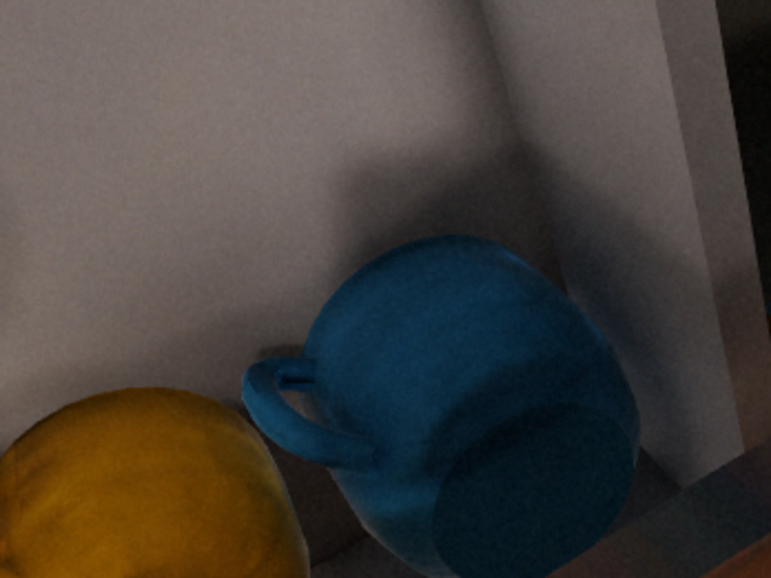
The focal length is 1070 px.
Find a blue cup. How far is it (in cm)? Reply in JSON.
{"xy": [459, 483], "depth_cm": 26.5}
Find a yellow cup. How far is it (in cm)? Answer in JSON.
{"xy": [202, 556], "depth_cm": 25.9}
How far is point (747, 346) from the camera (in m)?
0.25
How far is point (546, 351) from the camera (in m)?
0.27
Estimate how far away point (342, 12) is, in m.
0.27
